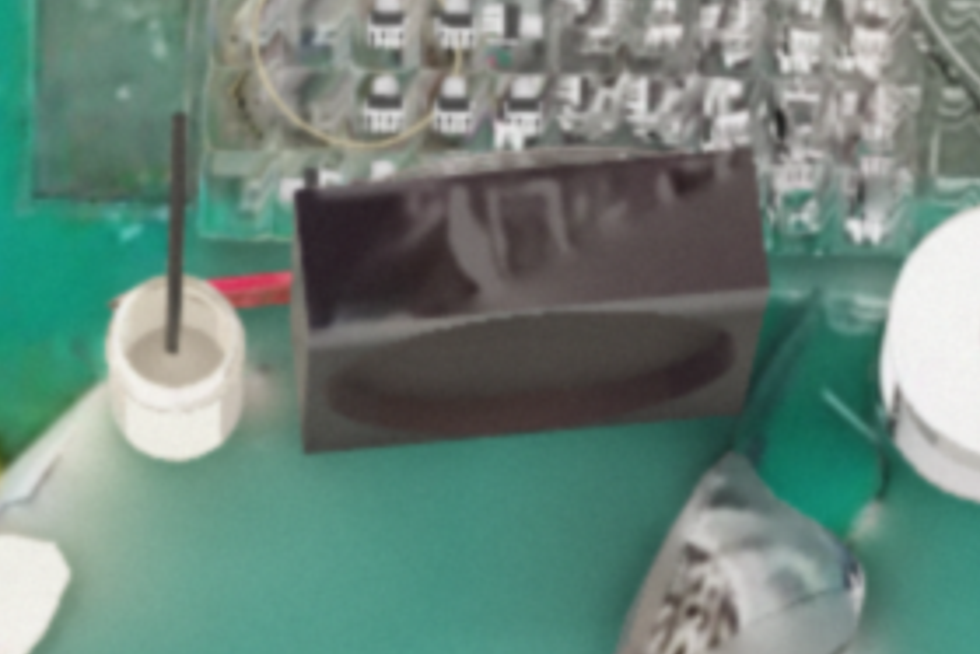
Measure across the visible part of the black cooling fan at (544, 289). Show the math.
Real size: about 12.3 cm
Edge pixels: (291, 313), (766, 269)
Size in the image = sqrt((766 - 291)^2 + (313 - 269)^2) = 477 px
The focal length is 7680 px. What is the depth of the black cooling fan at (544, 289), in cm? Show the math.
Distance from the camera = focal length * real size / size in the image = 7680 * 12.3 / 477 = 198.0 cm
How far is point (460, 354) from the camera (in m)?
2.044
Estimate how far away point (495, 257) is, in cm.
198.0
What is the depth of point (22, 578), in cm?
206.1
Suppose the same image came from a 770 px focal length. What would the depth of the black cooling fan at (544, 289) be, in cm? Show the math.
Distance from the camera = focal length * real size / size in the image = 770 * 12.3 / 477 = 19.9 cm
